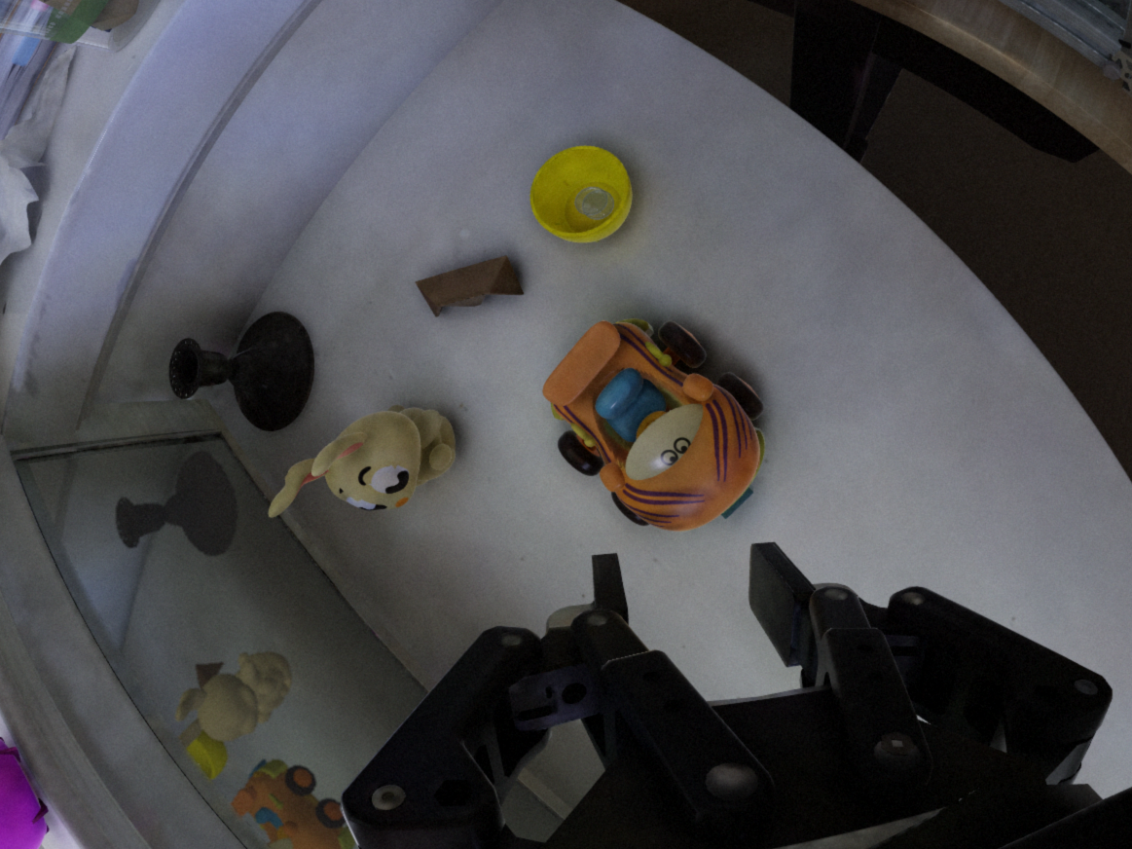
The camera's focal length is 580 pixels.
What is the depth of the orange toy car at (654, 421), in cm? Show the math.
Physical size ≈ 12.2 cm
Edge pixels: (572, 348), (744, 501)
Size in the image = √((744 − 572)² + (501 − 348)²) = 230 px
Distance from the camera = focal length × physical size / size in the image = 580 × 12.2 / 230 = 30.8 cm
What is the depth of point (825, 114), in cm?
51.3
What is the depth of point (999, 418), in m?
0.290
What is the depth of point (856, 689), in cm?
8.5
